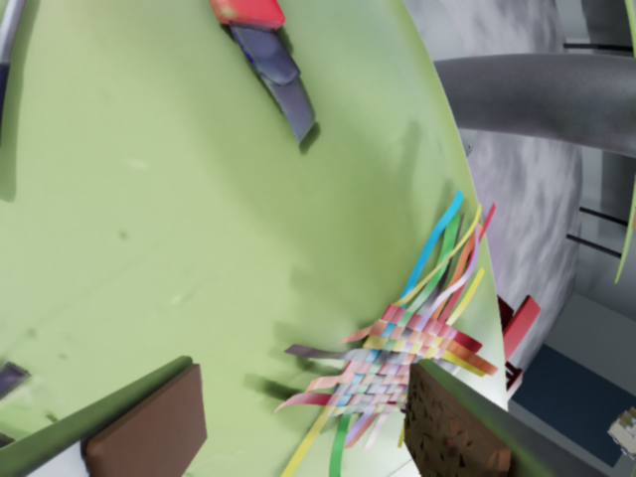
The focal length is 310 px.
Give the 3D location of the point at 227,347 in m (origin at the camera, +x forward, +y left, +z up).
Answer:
(0.194, 0.061, -0.073)

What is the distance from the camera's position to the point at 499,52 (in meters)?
1.351

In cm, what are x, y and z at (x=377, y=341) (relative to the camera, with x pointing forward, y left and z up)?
(26.2, -5.2, -9.1)

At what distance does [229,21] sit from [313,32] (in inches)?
2.11

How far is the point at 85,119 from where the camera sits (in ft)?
0.379

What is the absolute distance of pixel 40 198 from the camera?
11.3 centimetres

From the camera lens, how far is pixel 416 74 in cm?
20.1

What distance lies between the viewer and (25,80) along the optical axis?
91mm

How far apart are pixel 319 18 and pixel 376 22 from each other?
44 mm

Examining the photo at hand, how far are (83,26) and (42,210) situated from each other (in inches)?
3.76

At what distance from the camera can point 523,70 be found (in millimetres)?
373

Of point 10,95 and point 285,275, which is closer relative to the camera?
point 10,95

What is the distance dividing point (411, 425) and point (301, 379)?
18.3 cm

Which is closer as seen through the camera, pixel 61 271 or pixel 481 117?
pixel 61 271

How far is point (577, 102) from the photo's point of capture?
1.007 feet

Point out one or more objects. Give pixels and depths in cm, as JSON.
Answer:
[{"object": "red utility knife", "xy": [265, 48], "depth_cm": 13.9}, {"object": "multicoloured woven mat", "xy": [386, 339], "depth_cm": 26.7}]

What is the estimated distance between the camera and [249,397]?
0.217 m

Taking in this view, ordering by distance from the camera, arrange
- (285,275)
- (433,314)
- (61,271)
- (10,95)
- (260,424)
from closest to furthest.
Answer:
1. (10,95)
2. (61,271)
3. (285,275)
4. (260,424)
5. (433,314)
